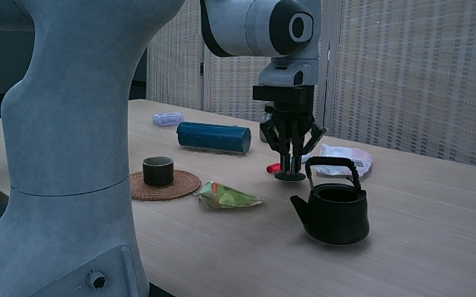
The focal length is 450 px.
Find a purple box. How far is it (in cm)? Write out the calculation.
Position in the image: (173, 119)
Endpoints: (151, 121), (183, 117)
Size in the image = sqrt((183 - 151)**2 + (121 - 117)**2) = 32 px
Real size ~ 9.6 cm
Distance = focal length * real size / size in the image = 450 * 9.6 / 32 = 135.0 cm
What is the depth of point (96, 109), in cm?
38.2
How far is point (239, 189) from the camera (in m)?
0.841
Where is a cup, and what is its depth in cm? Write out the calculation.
Position in the image: (152, 168)
Endpoints: (142, 171), (173, 171)
Size in the image = 173 - 142 = 31 px
Real size ~ 5.7 cm
Distance = focal length * real size / size in the image = 450 * 5.7 / 31 = 82.7 cm
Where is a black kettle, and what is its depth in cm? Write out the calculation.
Position in the image: (323, 221)
Endpoints: (293, 204), (366, 197)
Size in the image = sqrt((366 - 293)**2 + (204 - 197)**2) = 73 px
Real size ~ 10.3 cm
Distance = focal length * real size / size in the image = 450 * 10.3 / 73 = 63.5 cm
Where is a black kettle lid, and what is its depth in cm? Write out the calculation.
Position in the image: (300, 177)
Endpoints: (274, 175), (305, 175)
Size in the image = 305 - 274 = 31 px
Real size ~ 6.0 cm
Distance = focal length * real size / size in the image = 450 * 6.0 / 31 = 87.1 cm
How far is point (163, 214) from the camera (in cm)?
73.1
